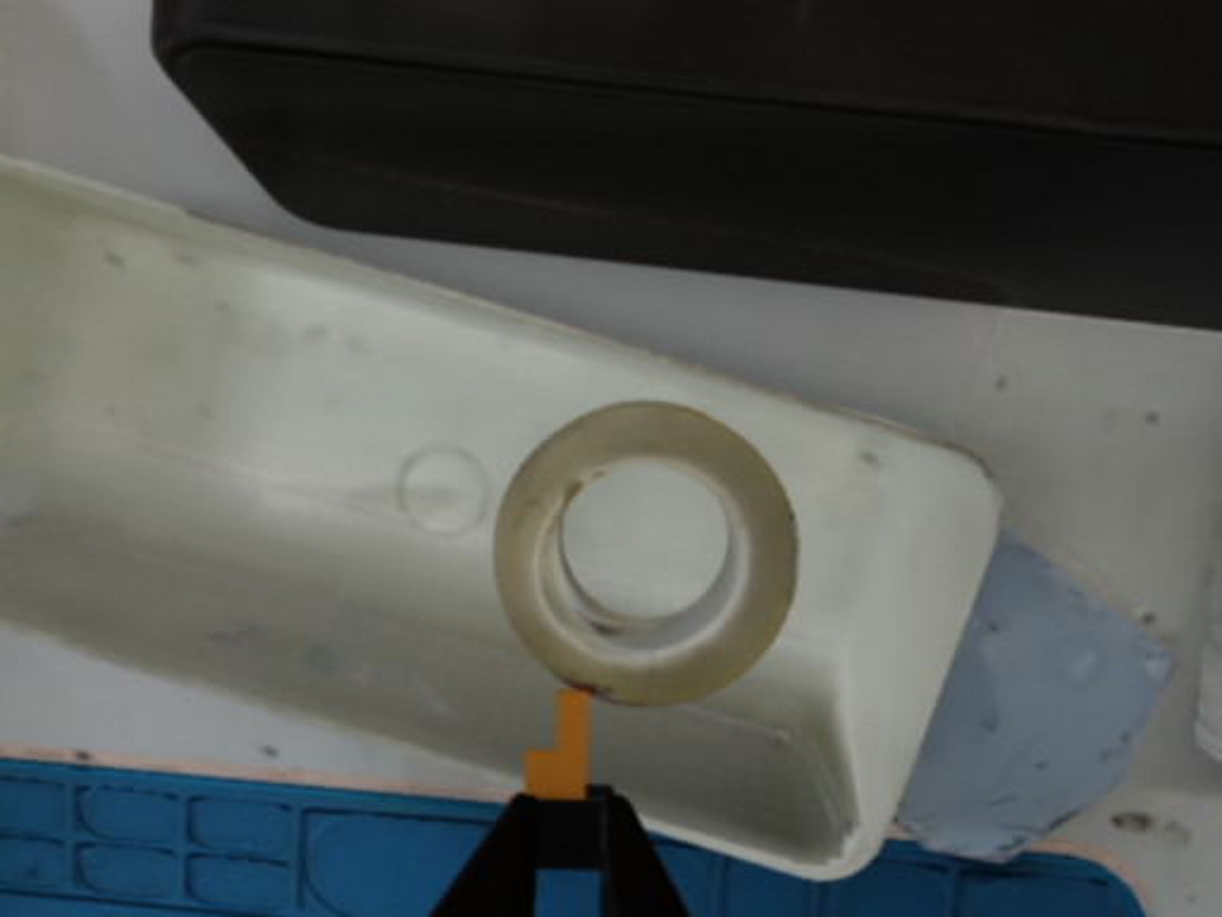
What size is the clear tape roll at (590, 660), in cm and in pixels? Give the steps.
Actual size ≈ 6.3 cm
Opposite edges: (538, 446), (755, 663)
Apparent size = sqrt((755 - 538)^2 + (663 - 446)^2) = 307 px
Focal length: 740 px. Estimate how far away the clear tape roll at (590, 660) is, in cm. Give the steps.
Distance from the camera = focal length * actual size / apparent size = 740 * 6.3 / 307 = 15.2 cm
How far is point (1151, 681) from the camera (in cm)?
17.1
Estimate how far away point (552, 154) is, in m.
0.129
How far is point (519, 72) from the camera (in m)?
0.110
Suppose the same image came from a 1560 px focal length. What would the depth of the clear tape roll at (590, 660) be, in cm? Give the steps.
Distance from the camera = focal length * actual size / apparent size = 1560 * 6.3 / 307 = 32.0 cm
